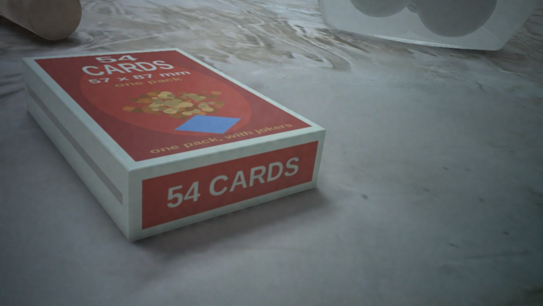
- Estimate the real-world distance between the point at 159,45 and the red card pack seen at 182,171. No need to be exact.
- 18 centimeters.
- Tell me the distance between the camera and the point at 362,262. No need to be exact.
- 12 centimeters.
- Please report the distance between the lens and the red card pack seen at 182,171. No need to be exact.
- 12 centimeters.
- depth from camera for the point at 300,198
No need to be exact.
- 14 centimeters.
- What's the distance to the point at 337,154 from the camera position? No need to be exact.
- 17 centimeters.
